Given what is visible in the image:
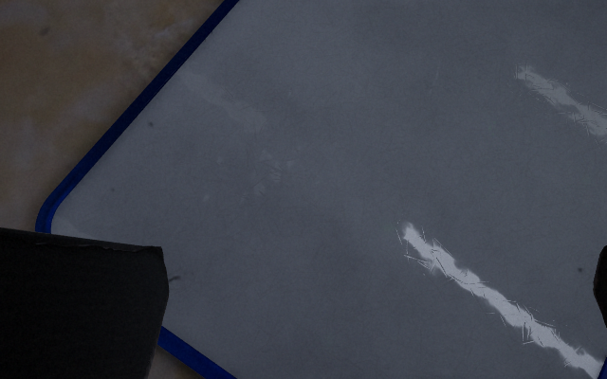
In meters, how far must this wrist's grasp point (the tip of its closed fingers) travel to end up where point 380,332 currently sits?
0.109

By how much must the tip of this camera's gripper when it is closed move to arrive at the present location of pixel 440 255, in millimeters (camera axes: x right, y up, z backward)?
(38, -16, -111)

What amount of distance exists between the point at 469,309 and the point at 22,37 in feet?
0.713

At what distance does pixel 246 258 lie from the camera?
0.711ft

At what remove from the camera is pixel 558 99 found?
0.252 metres

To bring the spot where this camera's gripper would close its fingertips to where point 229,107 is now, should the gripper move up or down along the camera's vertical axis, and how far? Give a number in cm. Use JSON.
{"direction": "up", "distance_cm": 4.4}

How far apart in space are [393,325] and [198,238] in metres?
0.080

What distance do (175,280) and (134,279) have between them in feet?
0.396

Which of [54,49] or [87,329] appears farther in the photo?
[54,49]

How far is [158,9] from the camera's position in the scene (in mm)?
259

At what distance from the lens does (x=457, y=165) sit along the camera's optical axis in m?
0.237

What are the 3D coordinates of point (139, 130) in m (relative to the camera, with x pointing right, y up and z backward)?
(-0.066, 0.024, -0.233)

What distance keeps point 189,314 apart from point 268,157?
69mm

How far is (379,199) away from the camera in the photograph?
22.9 centimetres

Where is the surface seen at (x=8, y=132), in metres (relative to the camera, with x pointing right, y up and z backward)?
(-0.120, 0.023, -0.232)

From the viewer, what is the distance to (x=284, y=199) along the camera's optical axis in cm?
22.6

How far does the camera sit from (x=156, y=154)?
0.751 feet

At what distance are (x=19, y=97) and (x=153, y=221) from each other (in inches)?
3.19

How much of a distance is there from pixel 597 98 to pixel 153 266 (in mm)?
223

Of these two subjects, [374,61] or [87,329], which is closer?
[87,329]

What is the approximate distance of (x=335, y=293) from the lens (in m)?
0.214

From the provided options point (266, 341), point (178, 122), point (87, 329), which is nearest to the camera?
point (87, 329)

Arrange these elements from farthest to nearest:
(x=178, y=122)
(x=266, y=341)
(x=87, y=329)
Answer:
1. (x=178, y=122)
2. (x=266, y=341)
3. (x=87, y=329)

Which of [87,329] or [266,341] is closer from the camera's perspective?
[87,329]

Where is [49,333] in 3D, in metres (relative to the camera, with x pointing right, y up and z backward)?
(-0.029, -0.016, -0.065)

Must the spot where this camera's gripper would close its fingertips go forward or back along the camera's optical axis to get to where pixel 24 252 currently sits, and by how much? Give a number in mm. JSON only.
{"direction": "back", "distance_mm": 53}

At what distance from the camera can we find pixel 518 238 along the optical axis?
8.96 inches
